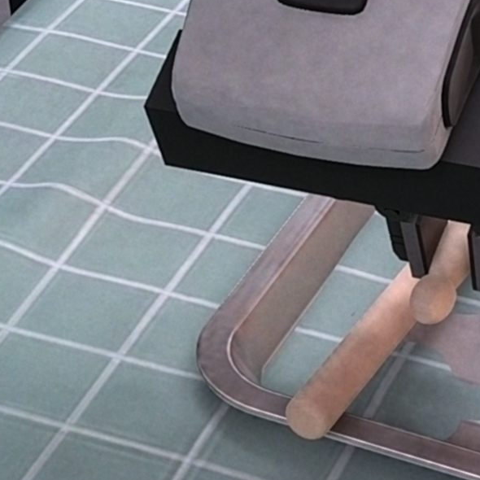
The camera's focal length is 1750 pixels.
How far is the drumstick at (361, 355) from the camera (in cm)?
57.1
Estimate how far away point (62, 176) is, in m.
0.719
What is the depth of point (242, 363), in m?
0.617
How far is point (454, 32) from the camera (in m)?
0.387
